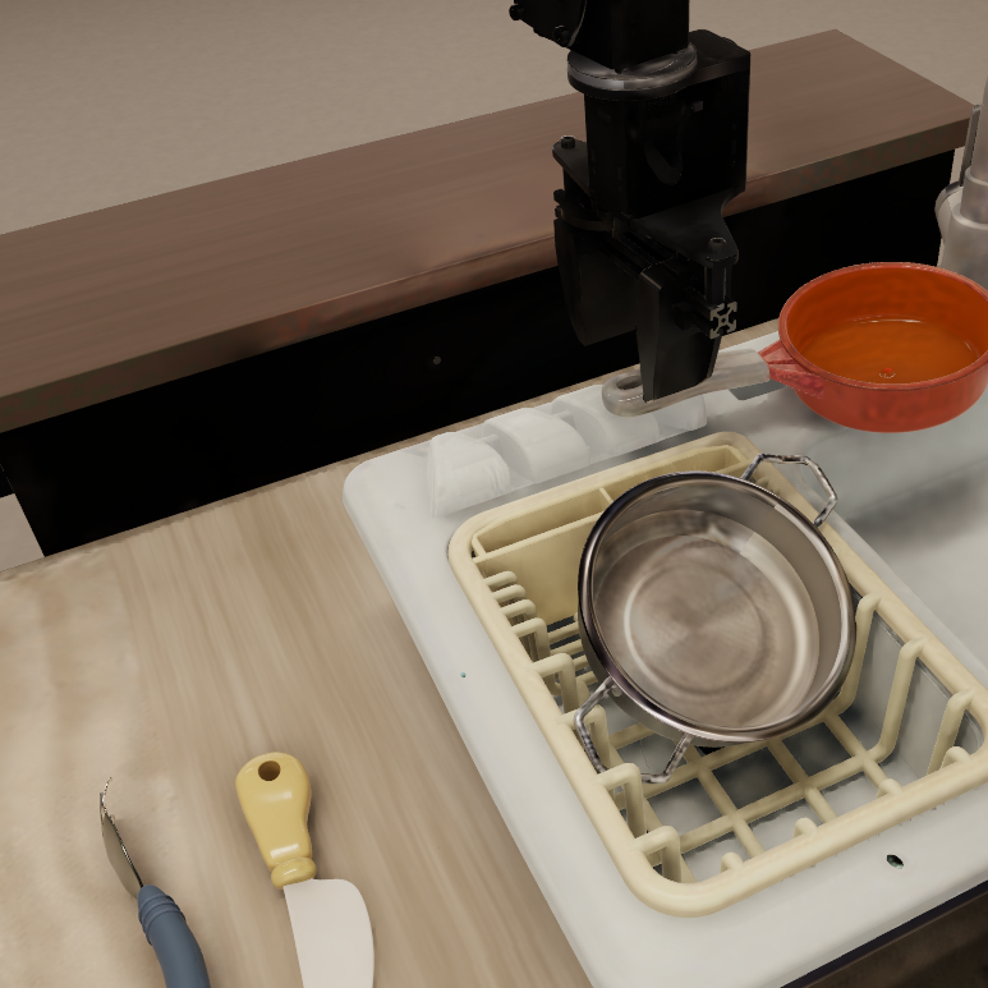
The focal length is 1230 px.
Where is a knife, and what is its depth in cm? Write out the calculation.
Position in the image: (279, 839)
Edges: (291, 921), (364, 900)
Apparent size = √((364 − 291)² + (921 − 900)²) = 76 px
Actual size ≈ 2.6 cm
Depth = focal length × actual size ÷ apparent size = 1230 × 2.6 ÷ 76 = 42.1 cm
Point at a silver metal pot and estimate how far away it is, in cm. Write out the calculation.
Position in the image: (745, 628)
Edges: (682, 471), (727, 746)
Apparent size = √((727 − 682)² + (746 − 471)²) = 279 px
Actual size ≈ 10.0 cm
Depth = focal length × actual size ÷ apparent size = 1230 × 10.0 ÷ 279 = 44.1 cm
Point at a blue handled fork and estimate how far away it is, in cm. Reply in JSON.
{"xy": [156, 915], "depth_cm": 42.3}
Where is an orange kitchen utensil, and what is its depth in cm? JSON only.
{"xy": [895, 340], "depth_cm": 54.6}
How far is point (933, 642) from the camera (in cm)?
41.1
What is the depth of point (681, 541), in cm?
46.1
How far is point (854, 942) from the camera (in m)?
0.345
